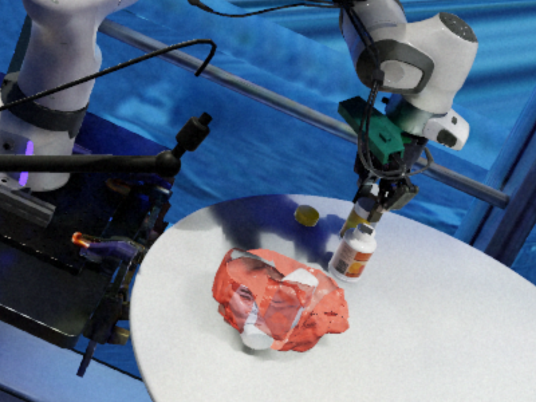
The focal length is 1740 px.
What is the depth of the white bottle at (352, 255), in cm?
280.6
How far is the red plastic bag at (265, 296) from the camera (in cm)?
264.0
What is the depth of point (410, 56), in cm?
251.3
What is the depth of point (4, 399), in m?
3.904
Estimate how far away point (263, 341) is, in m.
2.543
